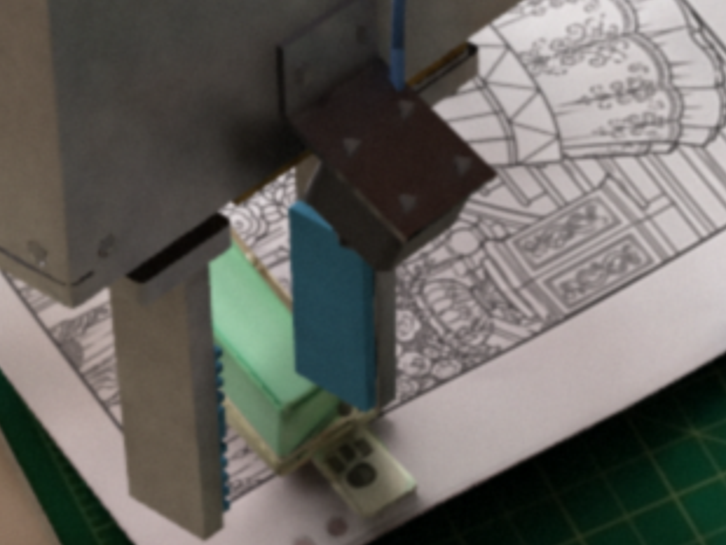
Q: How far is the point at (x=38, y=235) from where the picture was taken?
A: 0.935 meters.
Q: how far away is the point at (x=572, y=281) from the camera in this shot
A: 1.185 meters.
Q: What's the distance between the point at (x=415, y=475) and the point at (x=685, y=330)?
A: 0.079 meters.
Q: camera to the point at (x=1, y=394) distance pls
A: 1.168 meters.
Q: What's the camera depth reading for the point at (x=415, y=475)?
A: 1.147 meters.
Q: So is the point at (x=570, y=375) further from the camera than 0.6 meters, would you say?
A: Yes.
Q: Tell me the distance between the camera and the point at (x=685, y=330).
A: 1.177 meters.
